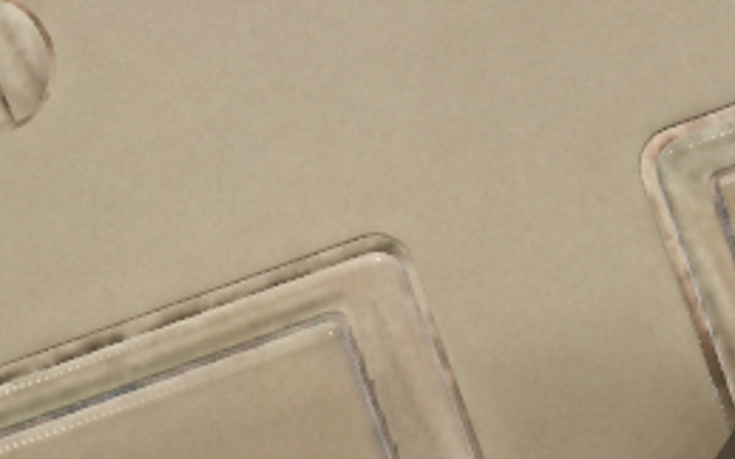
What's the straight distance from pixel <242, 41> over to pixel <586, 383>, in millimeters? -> approximately 25 mm
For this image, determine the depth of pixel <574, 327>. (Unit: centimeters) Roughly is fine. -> approximately 8 cm
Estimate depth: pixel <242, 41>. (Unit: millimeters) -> approximately 80 mm
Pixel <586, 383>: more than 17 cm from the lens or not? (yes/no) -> no
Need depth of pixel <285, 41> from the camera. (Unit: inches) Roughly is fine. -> approximately 3 in
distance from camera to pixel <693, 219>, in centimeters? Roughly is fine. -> approximately 8 cm
